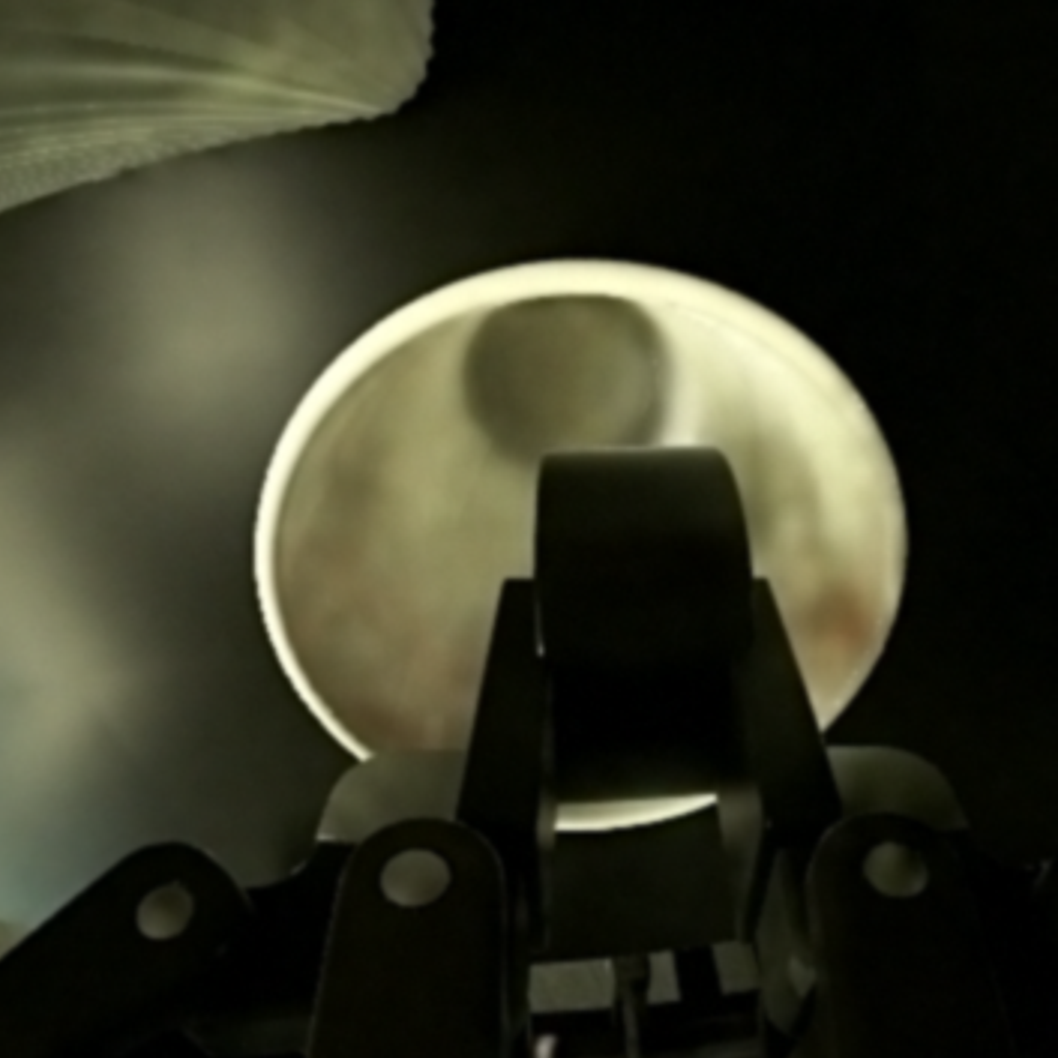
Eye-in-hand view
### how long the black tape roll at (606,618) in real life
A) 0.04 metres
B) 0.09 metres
A) 0.04 metres

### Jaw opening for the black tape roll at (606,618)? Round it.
0.02 metres.

